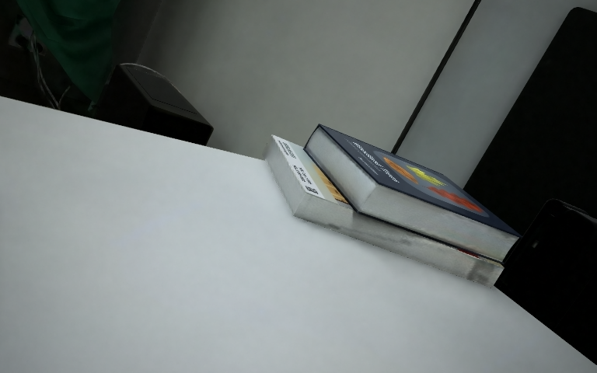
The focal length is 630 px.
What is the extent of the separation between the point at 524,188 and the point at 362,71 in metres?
0.601

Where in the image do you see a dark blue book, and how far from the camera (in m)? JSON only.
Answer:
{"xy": [375, 180], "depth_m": 0.712}

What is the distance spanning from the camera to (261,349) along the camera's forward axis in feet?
1.393

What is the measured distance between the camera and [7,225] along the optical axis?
16.46 inches

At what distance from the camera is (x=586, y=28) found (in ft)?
3.861

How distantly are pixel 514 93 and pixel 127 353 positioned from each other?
109.7cm

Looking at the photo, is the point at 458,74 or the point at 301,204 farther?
the point at 458,74

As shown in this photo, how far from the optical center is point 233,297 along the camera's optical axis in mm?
473

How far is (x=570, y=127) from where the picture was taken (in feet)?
3.810

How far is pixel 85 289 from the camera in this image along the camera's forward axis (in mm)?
393

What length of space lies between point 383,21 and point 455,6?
22.4cm

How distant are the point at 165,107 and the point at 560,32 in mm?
1075

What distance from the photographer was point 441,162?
137.6 centimetres

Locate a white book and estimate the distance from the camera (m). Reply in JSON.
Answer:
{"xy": [305, 176], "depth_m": 0.760}

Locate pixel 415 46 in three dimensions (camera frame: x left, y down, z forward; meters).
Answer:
(-0.283, -0.339, 1.526)

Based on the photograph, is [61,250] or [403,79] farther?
[403,79]

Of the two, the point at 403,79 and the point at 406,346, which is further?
the point at 403,79

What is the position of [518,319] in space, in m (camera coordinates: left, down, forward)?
(-0.260, 0.158, 0.747)

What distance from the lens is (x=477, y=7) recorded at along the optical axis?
1.388m
